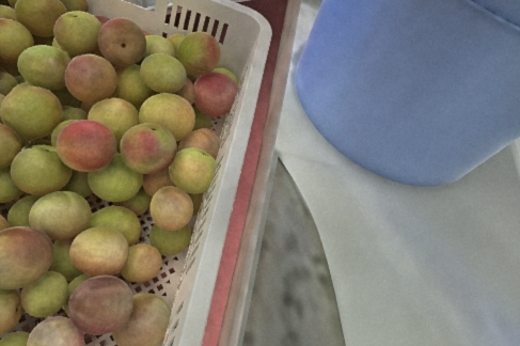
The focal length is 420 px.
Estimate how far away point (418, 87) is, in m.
0.37
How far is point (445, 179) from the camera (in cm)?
47.7
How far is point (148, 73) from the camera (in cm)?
47.4
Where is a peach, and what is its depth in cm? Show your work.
Location: (91, 71)
Endpoints: (91, 54), (91, 102)
Span in pixels = 102 - 54 = 48 px
True span: about 5.3 cm
Distance from the camera = focal length * true span / span in pixels = 420 * 5.3 / 48 = 46.4 cm
